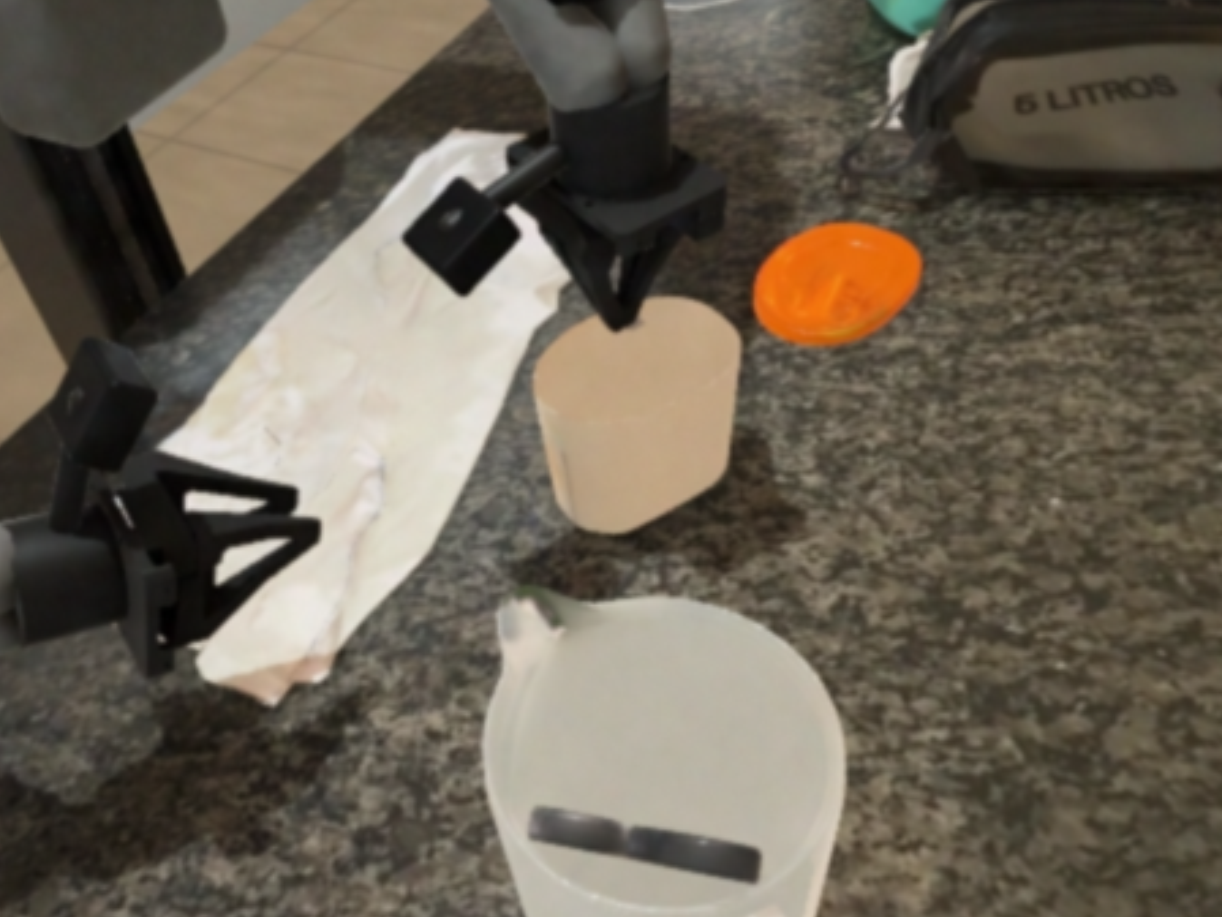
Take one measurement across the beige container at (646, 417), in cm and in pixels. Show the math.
Physical size ≈ 10.9 cm
Edge pixels: (544, 435), (734, 394)
Size in the image = √((734 - 544)² + (435 - 394)²) = 194 px
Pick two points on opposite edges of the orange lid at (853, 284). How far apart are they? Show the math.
Physical size ≈ 10.7 cm
Edge pixels: (756, 284), (917, 284)
Size in the image = 917 - 756 = 161 px
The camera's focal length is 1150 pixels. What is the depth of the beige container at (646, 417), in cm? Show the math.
Depth = focal length · physical size / size in the image = 1150 · 10.9 / 194 = 64.6 cm
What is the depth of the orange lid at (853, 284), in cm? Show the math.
Depth = focal length · physical size / size in the image = 1150 · 10.7 / 161 = 76.4 cm
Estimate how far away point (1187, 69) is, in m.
0.756
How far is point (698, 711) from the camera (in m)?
0.480
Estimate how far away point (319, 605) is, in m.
0.675
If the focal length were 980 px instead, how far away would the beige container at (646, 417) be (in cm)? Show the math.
Depth = focal length · physical size / size in the image = 980 · 10.9 / 194 = 55.1 cm
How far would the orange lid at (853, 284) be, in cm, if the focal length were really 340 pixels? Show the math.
Depth = focal length · physical size / size in the image = 340 · 10.7 / 161 = 22.6 cm
